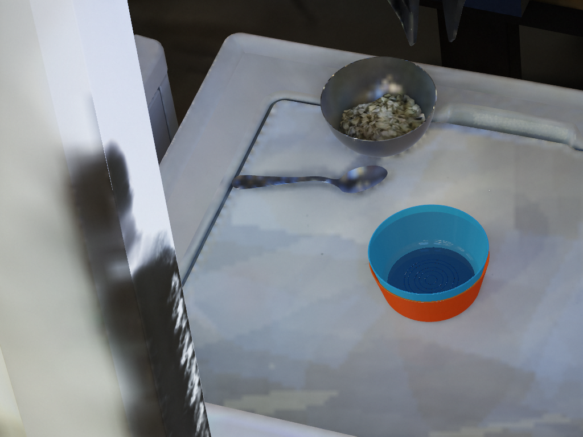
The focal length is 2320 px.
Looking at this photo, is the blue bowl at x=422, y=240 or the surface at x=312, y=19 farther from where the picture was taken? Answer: The surface at x=312, y=19.
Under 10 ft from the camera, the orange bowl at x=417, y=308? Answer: Yes.
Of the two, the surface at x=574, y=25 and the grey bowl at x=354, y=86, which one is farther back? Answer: The surface at x=574, y=25.
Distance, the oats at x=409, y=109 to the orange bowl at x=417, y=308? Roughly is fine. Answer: 1 ft.
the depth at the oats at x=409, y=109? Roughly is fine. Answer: 8 ft.
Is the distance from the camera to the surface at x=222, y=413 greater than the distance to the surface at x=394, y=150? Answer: No.
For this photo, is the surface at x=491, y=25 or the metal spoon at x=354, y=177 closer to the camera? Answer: The metal spoon at x=354, y=177.
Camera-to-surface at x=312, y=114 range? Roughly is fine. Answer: 8 ft.
